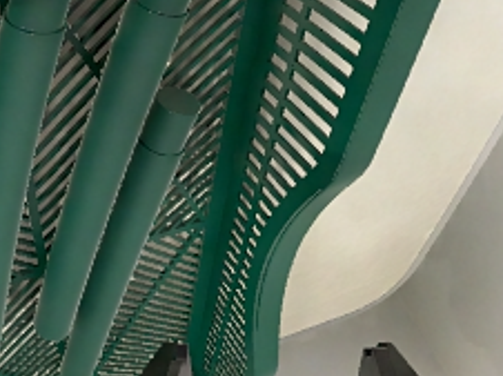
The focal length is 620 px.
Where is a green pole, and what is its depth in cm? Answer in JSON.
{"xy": [161, 12], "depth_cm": 17.9}
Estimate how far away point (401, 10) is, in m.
0.17
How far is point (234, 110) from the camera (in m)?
0.26
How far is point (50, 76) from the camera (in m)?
0.18
